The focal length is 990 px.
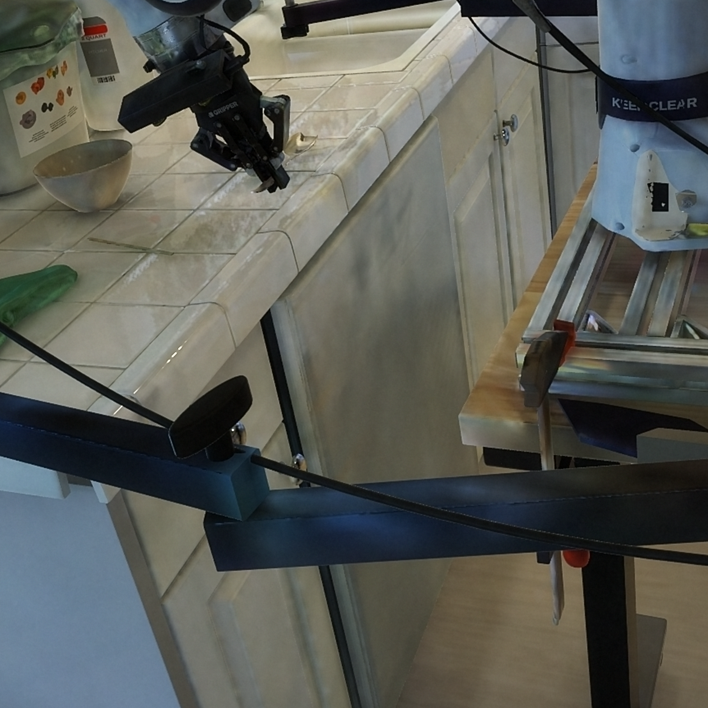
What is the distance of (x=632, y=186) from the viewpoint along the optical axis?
0.88 meters

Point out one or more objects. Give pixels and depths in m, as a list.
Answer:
- container (6, 62): 1.246 m
- beige bowl (80, 189): 1.183 m

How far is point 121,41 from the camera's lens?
4.767 ft

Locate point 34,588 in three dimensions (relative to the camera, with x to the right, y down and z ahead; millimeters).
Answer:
(-305, 223, 938)

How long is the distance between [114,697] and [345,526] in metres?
0.70

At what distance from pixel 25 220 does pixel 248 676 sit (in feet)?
2.04

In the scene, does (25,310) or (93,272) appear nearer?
(25,310)

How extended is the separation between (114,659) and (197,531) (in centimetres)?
14.4

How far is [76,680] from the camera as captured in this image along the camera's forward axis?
1003 mm

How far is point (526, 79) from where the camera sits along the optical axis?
7.036ft

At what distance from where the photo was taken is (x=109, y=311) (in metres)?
0.98

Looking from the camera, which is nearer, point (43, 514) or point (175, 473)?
point (175, 473)

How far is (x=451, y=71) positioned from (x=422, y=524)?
4.256 feet

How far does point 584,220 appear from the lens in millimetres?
976

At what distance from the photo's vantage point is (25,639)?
99.5 cm

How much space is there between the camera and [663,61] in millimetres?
824

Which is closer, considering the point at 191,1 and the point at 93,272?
the point at 191,1

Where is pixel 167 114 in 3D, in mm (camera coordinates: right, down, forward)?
(-188, -242, 994)
